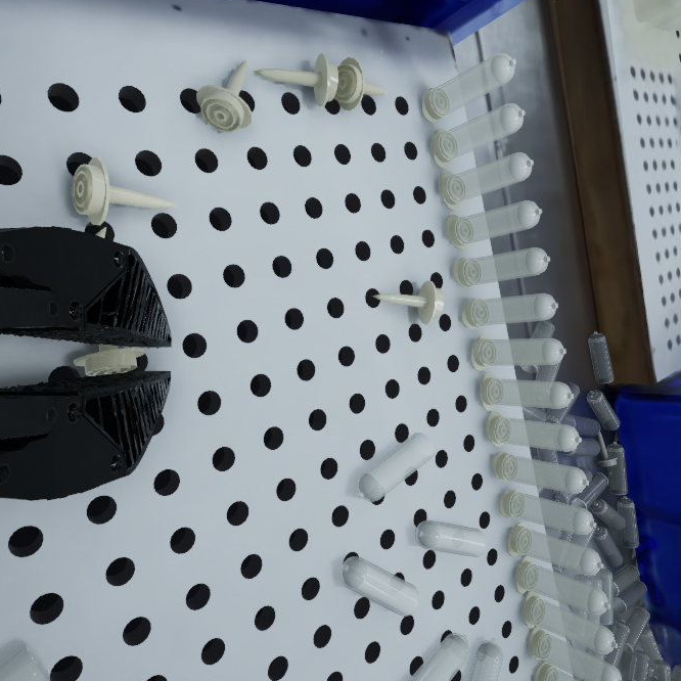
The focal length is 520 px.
1. what is distance between the cream spike cap at [95, 182] and the surface at [307, 517]
16.4 cm
2. Estimate the true distance between the surface at [477, 360] and the surface at [405, 330].
5.7 cm
3. dist the surface at [365, 652] to the surface at [276, 180]?
23.9 cm
